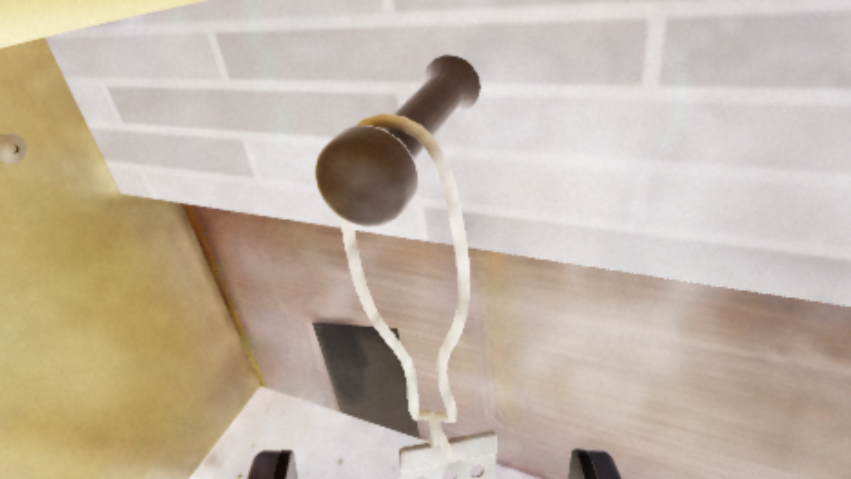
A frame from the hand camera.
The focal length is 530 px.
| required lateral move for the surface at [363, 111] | left |
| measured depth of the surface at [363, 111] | 5 inches |
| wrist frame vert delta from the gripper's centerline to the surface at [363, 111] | up: 2 inches |
